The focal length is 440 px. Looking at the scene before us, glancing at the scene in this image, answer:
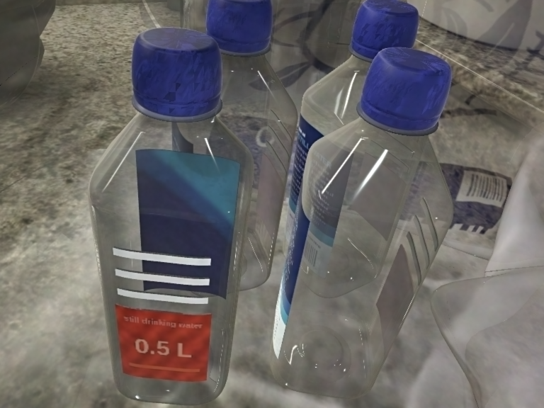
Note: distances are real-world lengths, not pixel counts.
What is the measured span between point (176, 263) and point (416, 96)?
4.15 inches

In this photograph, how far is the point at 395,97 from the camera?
156 mm

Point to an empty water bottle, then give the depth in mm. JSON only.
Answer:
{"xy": [185, 279], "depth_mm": 172}

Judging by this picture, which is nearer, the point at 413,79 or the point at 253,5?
the point at 413,79

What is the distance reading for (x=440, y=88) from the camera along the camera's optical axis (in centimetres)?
15.4

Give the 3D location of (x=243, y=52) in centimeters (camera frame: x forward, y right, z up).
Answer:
(20.4, -1.3, 6.9)

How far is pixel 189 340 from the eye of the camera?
0.195 metres

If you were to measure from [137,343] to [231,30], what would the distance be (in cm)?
14.5

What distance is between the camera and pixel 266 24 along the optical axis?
20.1 centimetres

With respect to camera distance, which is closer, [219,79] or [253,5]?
[219,79]

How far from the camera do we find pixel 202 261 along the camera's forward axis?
0.167 meters

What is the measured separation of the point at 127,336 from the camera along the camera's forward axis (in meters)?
0.195

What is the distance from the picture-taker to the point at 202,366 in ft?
0.683

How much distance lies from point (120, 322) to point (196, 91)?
106 millimetres

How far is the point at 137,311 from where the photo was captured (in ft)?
0.604

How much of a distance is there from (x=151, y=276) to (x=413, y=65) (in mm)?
124

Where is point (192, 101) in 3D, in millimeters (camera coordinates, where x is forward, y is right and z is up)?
(147, -26, 34)

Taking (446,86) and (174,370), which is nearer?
(446,86)
